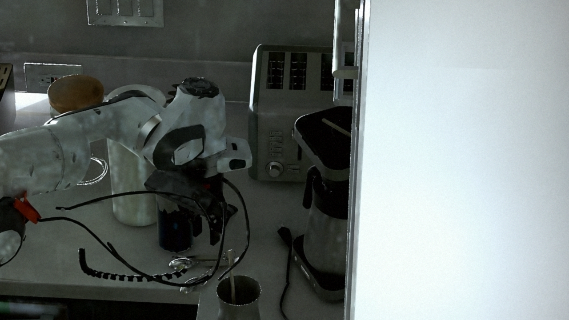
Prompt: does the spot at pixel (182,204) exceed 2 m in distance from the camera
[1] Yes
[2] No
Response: [1] Yes

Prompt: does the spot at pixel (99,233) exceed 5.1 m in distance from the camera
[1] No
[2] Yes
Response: [1] No

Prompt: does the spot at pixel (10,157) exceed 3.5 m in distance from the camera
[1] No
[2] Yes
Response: [1] No

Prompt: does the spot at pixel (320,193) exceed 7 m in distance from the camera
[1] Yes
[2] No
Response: [2] No

